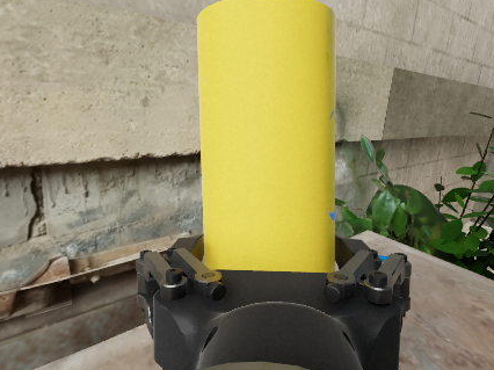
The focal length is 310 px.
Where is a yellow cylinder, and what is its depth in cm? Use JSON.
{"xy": [261, 49], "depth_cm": 16.4}
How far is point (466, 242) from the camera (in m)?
0.98
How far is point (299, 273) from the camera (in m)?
0.14
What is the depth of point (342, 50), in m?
1.17
